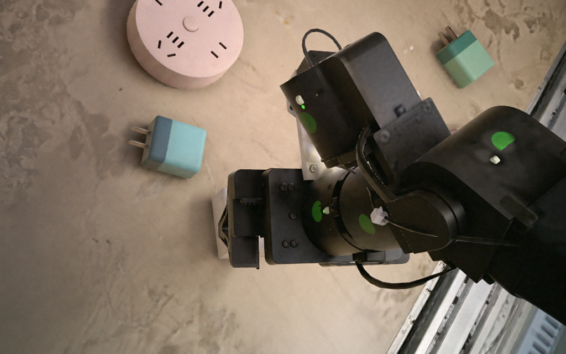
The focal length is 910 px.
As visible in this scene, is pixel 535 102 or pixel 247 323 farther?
pixel 535 102

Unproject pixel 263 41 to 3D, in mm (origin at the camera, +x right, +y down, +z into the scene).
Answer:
(-19, -128, 859)

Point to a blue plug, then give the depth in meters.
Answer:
(173, 152), 0.756 meters

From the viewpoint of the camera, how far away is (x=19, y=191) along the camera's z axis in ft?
2.358

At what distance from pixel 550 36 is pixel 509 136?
0.596 meters

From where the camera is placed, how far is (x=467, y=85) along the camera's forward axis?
0.934m

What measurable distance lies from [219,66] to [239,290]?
7.71 inches

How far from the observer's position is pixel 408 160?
0.511 metres

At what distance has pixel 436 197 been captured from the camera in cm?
46.0

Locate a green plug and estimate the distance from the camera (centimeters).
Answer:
(467, 55), 92.7 centimeters

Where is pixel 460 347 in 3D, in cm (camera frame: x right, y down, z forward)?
(16.6, 16.0, 85.0)

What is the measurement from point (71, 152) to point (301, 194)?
22.8 centimetres

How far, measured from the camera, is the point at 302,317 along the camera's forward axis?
789 mm

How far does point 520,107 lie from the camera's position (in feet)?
3.193

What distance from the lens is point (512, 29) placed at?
100.4cm

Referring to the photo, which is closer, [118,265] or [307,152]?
[307,152]

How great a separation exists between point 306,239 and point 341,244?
36 millimetres

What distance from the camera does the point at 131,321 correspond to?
28.55 inches

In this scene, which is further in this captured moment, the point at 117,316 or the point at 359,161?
the point at 117,316
